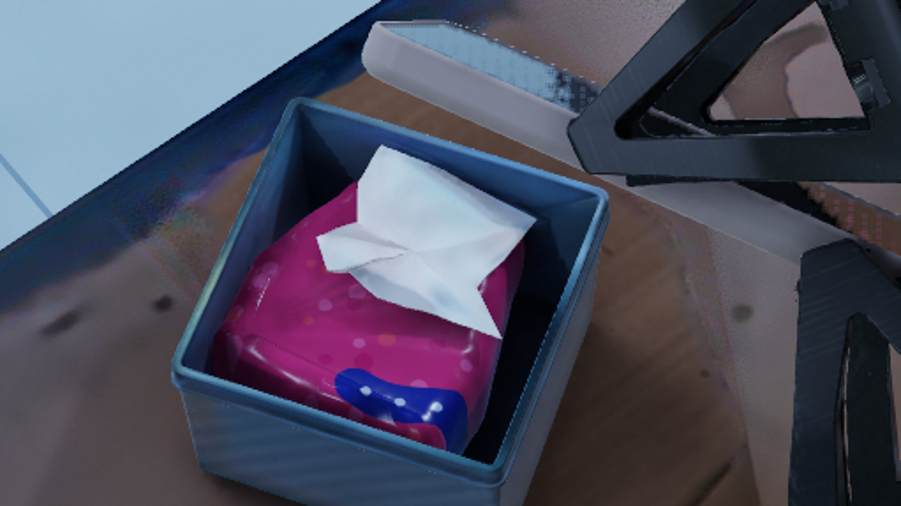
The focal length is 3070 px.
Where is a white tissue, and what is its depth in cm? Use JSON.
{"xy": [446, 233], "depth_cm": 107.5}
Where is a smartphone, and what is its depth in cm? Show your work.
Location: (452, 80)
Edges: (370, 31), (571, 118)
Apparent span = sqrt((571 - 370)^2 + (118 - 31)^2) = 219 px
True span ≈ 4.8 cm
Distance from the camera = focal length * true span / apparent span = 3070 * 4.8 / 219 = 67.3 cm
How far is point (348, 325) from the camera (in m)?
1.064
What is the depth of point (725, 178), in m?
0.620
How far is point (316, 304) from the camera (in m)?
1.068
